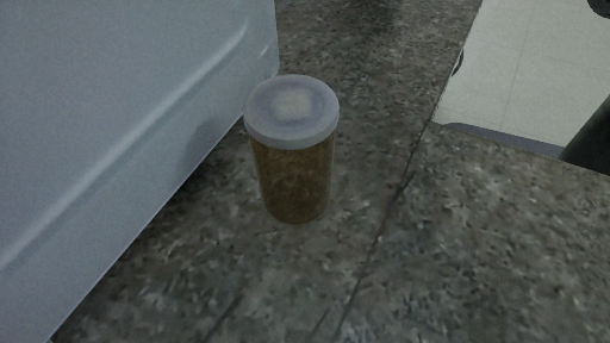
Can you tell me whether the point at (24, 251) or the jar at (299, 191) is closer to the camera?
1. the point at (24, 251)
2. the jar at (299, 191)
1
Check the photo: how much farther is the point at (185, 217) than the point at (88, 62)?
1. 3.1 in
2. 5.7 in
2
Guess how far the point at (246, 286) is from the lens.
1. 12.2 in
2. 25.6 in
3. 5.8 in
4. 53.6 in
1
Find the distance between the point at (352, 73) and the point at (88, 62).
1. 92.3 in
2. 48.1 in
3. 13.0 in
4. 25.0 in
3
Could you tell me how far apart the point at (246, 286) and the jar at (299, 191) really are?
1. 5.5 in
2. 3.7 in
2
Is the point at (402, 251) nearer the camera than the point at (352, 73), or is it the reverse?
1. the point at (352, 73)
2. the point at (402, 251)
2
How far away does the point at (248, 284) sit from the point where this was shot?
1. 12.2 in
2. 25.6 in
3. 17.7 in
1
